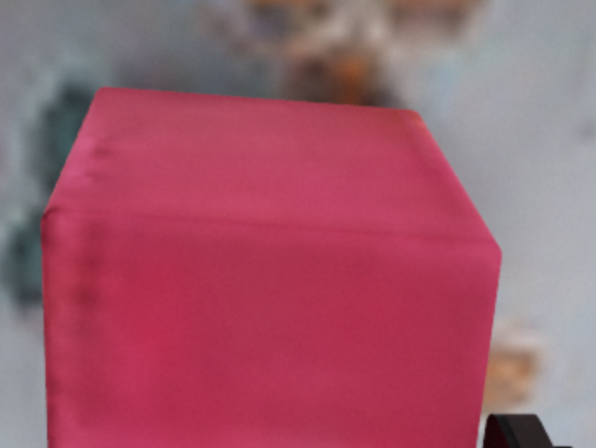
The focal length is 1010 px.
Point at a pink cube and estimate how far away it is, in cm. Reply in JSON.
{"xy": [244, 342], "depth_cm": 15.7}
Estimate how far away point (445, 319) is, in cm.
15.5
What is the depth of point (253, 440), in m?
0.164
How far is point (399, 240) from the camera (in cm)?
15.0
